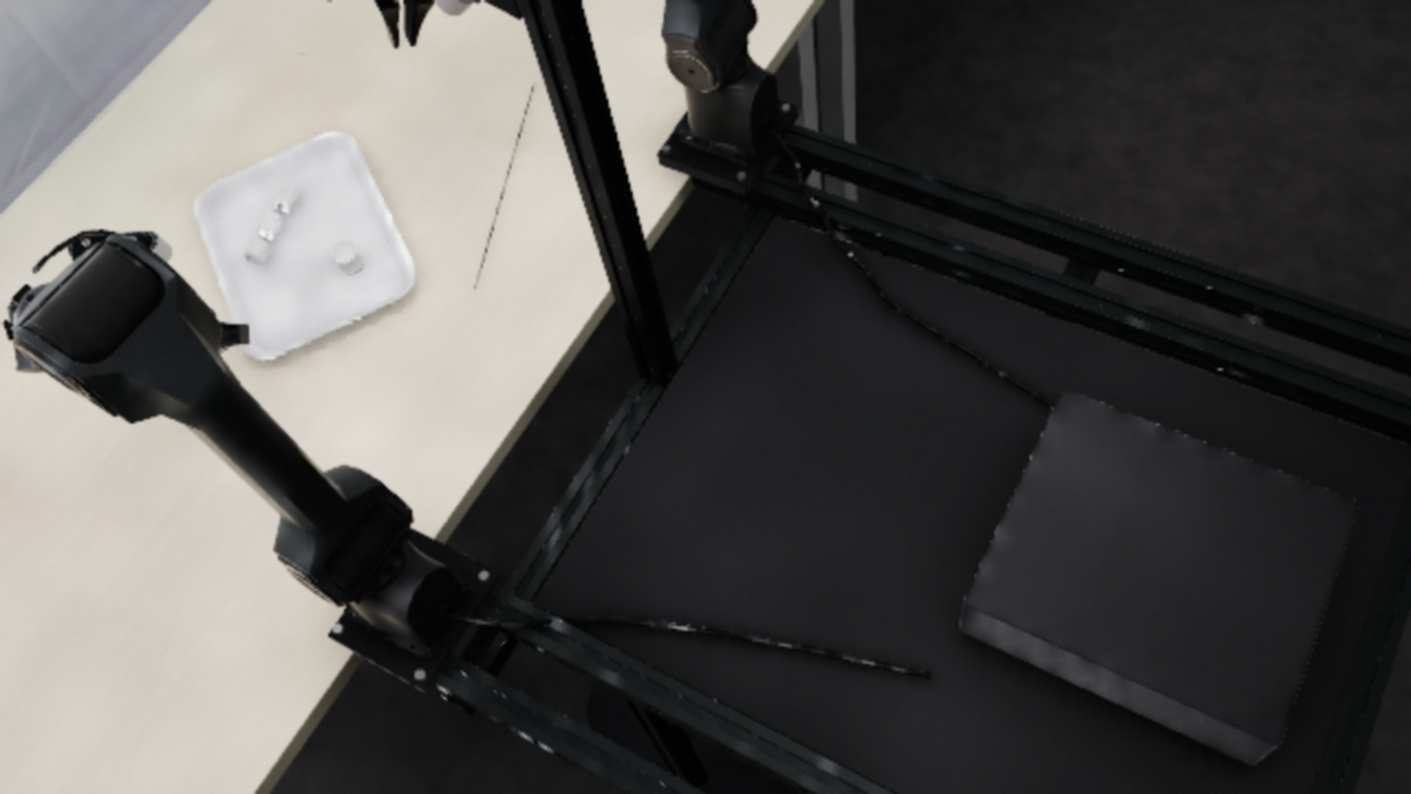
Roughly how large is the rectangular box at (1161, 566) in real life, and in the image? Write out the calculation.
True span ≈ 24.0 cm
Edge pixels: (1110, 700), (1209, 443)
Span in pixels = √((1209 - 1110)² + (700 - 443)²) = 275 px
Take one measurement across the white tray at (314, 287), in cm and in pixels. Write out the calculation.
True span ≈ 20.0 cm
Edge pixels: (218, 283), (385, 204)
Span in pixels = √((385 - 218)² + (283 - 204)²) = 185 px
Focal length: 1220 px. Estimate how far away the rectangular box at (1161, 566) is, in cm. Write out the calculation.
Depth = focal length × true span / span in pixels = 1220 × 24.0 / 275 = 106.5 cm
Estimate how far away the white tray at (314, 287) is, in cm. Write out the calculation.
Depth = focal length × true span / span in pixels = 1220 × 20.0 / 185 = 131.9 cm
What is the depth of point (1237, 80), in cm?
227.2
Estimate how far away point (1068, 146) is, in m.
2.242
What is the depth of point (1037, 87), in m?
2.321
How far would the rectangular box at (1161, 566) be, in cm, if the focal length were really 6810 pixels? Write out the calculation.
Depth = focal length × true span / span in pixels = 6810 × 24.0 / 275 = 594.3 cm
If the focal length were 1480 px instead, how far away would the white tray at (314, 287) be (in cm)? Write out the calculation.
Depth = focal length × true span / span in pixels = 1480 × 20.0 / 185 = 160.0 cm
